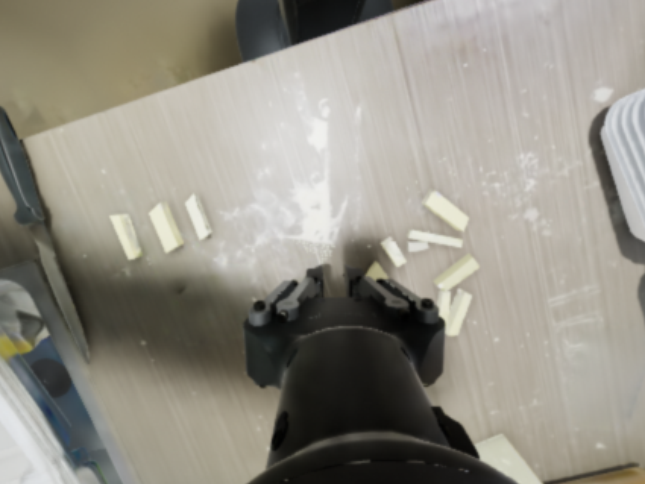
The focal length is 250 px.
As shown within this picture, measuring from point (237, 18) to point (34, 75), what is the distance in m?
1.046

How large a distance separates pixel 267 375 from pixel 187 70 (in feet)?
4.506

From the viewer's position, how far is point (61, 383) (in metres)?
0.462

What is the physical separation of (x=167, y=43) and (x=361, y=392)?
1.490 meters

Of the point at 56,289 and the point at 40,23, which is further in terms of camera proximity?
the point at 40,23

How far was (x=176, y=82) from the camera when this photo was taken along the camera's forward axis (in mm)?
1044

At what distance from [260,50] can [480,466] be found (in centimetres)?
104.1

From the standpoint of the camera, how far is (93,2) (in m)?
0.965

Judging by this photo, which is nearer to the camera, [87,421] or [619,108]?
[619,108]

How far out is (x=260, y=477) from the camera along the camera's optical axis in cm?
4.3

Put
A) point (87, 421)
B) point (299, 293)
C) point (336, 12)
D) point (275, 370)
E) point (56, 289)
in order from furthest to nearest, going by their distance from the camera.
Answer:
point (336, 12), point (87, 421), point (56, 289), point (299, 293), point (275, 370)

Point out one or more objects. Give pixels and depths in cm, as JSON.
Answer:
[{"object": "cheese stick", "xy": [459, 311], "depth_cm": 27.3}, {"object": "dark handled knife", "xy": [9, 150], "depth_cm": 22.5}]

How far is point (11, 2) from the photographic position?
96.0 cm

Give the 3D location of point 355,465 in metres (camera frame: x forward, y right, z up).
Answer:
(0.038, 0.004, -0.031)

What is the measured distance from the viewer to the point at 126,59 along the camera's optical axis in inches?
40.12

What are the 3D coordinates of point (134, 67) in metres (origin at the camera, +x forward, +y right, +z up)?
(1.027, -0.850, 0.787)

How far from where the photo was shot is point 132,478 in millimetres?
329

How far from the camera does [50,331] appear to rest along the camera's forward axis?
28.3 cm
